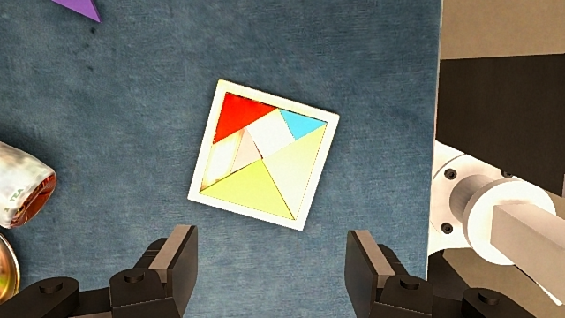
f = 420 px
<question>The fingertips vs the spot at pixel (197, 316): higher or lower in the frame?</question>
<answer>The fingertips are higher in the frame.</answer>
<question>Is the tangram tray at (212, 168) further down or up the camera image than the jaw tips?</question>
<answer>In the camera image, the tangram tray at (212, 168) appears further up.</answer>
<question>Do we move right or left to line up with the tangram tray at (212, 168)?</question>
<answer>That's left.</answer>
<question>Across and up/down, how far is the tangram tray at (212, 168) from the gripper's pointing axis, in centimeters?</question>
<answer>Move the gripper 5.8 centimeters left and 2.6 centimeters down.</answer>
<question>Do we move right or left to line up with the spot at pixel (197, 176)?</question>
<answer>That's left.</answer>
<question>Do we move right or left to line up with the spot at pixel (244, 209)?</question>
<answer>That's left.</answer>
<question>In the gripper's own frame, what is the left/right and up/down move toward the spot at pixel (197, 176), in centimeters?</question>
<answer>The alignment correction needed for the spot at pixel (197, 176) in the tool frame is 7.1 centimeters left and 3.3 centimeters down.</answer>
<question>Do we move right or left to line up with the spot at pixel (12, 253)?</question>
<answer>That's left.</answer>
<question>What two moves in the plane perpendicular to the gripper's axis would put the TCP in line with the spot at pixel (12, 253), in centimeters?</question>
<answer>The alignment correction needed for the spot at pixel (12, 253) in the gripper's frame is 25.1 centimeters left and 10.8 centimeters down.</answer>
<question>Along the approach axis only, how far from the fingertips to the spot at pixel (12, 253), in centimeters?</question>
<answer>24.3 centimeters ahead.</answer>
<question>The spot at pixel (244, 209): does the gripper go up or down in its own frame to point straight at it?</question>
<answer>In gripper coordinates, the vertical direction toward the spot at pixel (244, 209) is down.</answer>
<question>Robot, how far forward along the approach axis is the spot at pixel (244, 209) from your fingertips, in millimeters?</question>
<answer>Approx. 246 millimeters.</answer>
